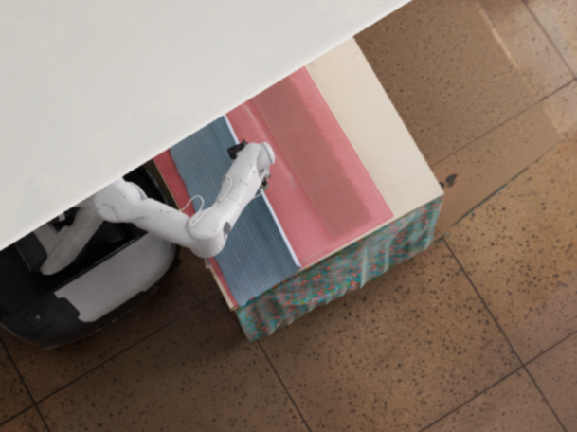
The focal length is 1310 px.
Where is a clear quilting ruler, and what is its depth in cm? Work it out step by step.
Pixel: (318, 174)
Edges: (291, 169), (330, 146)
Apparent size = sqrt((330 - 291)**2 + (169 - 146)**2) = 45 px
Actual size ~ 15.1 cm
Distance from the camera = focal length * actual size / apparent size = 1310 * 15.1 / 45 = 439.6 cm
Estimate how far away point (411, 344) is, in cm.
495.6
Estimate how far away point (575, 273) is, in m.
5.045
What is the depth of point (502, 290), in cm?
502.2
